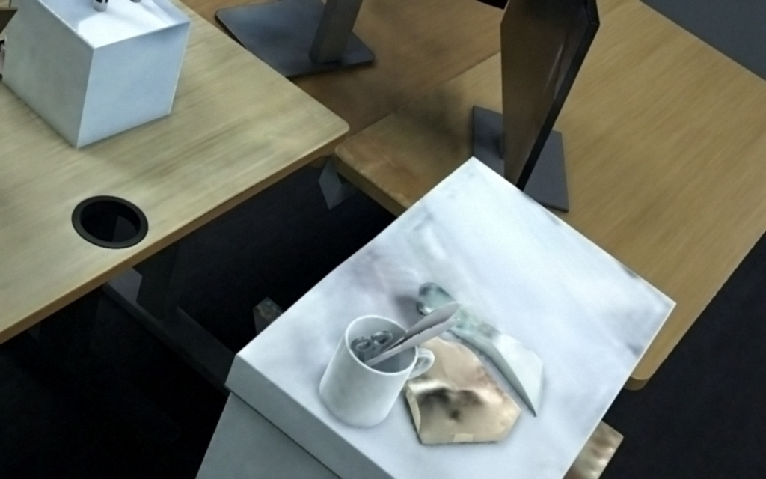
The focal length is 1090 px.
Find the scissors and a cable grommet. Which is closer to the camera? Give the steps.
Scissors: at (375, 353), depth ≈ 98.4 cm
Cable grommet: at (95, 207), depth ≈ 137.6 cm
Comparison: 98.4 < 137.6
Closer: scissors
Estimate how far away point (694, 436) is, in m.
2.620
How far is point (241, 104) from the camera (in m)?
1.614
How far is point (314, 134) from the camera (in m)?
1.619
